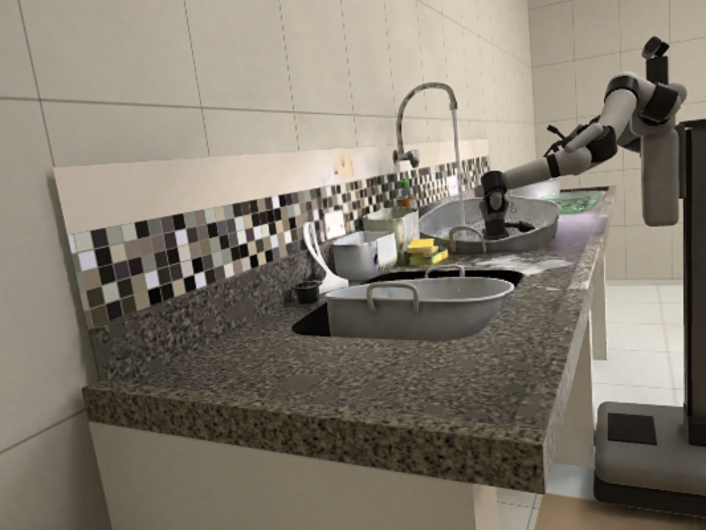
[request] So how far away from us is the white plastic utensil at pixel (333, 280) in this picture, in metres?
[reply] 1.33 m.
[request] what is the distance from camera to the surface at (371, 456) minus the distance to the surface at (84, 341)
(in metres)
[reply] -0.23 m.
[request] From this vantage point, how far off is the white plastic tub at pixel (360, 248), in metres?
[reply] 1.37 m.
